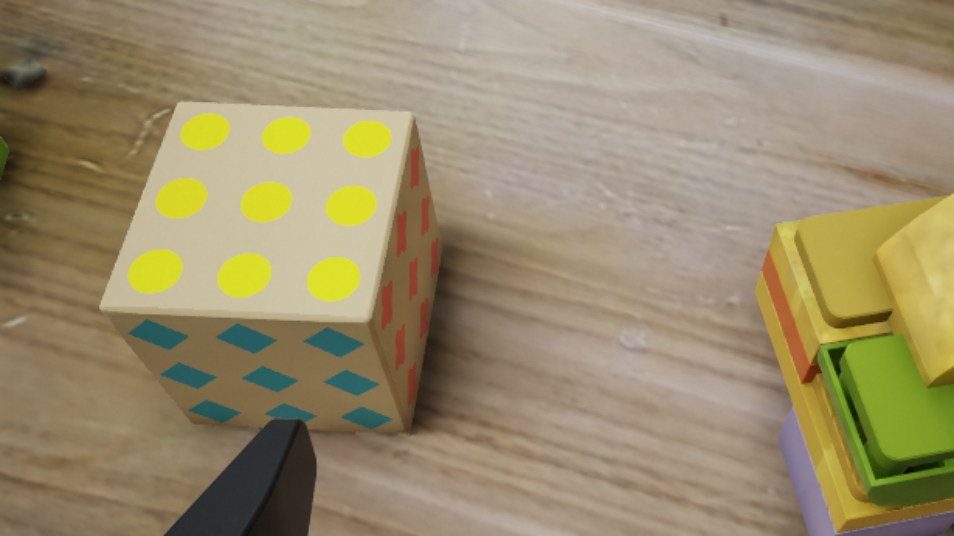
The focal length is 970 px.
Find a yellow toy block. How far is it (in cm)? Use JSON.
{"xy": [810, 265], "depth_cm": 21.0}
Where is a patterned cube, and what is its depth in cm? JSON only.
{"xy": [222, 279], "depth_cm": 20.0}
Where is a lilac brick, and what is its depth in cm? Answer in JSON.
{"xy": [929, 525], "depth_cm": 22.4}
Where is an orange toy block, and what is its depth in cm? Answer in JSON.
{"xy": [768, 270], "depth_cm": 23.1}
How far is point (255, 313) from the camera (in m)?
0.20
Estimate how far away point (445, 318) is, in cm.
26.2
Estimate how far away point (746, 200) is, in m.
0.29
